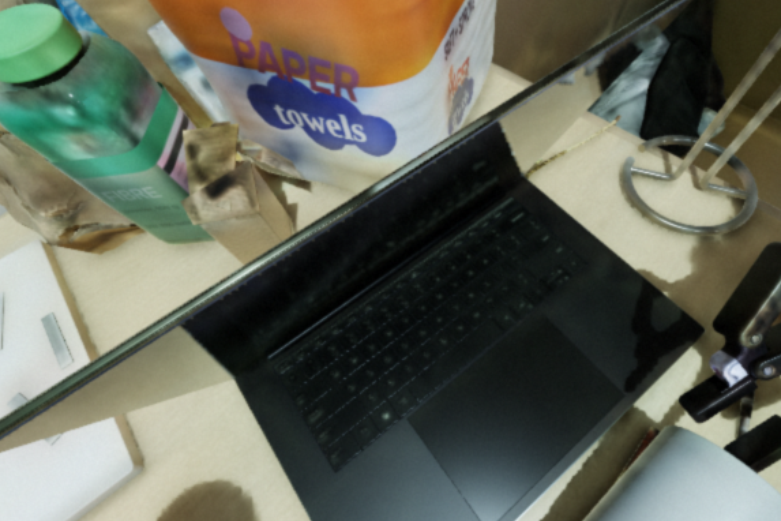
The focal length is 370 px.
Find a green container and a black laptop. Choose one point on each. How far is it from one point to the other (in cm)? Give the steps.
Green container: at (142, 124), depth: about 29.1 cm
Black laptop: at (466, 291), depth: about 34.1 cm
Offset in the image plane: about 29.2 cm
Depth offset = 34.1 - 29.1 = 5.0 cm
Total distance = sqrt(offset in the image plane^2 + depth offset^2) = sqrt(29.2^2 + 5.0^2) = 29.6 cm
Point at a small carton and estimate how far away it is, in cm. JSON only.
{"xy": [210, 156], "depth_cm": 30.1}
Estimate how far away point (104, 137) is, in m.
0.269
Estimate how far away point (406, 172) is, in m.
0.139
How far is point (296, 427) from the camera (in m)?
0.297
